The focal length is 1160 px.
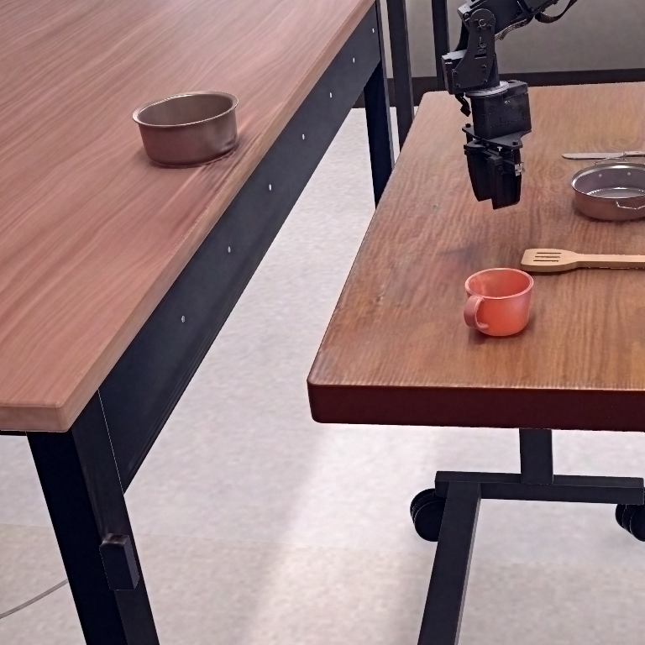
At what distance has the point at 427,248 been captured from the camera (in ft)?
3.926

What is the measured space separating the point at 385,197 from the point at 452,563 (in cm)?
63.9

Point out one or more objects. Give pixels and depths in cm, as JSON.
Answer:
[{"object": "silver knife", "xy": [605, 154], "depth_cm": 136.0}, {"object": "round metal container", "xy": [205, 124], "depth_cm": 133.8}, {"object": "silver pot", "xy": [622, 180], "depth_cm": 126.5}, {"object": "slotted wooden utensil", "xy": [554, 257], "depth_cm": 112.6}, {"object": "orange-red cup", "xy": [486, 291], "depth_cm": 104.4}]

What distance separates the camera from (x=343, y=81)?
6.345ft

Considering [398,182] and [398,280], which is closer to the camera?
[398,280]

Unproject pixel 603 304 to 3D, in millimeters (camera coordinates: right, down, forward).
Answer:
(253, -16, 1049)

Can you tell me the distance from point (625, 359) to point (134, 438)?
45.4cm

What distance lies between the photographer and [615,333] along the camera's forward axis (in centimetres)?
100.1

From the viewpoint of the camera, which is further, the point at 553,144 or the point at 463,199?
the point at 553,144

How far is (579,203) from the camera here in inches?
48.07

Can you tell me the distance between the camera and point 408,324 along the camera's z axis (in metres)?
1.058

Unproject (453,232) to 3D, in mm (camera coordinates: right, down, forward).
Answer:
(138, -95, 1224)

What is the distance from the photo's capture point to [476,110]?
1.055 metres

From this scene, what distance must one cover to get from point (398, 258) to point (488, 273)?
162 millimetres

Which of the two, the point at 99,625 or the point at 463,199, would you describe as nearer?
the point at 99,625

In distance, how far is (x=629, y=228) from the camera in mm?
1182

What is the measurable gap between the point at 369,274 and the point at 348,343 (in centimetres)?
13.9

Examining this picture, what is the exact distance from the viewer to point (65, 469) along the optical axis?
98.1 cm
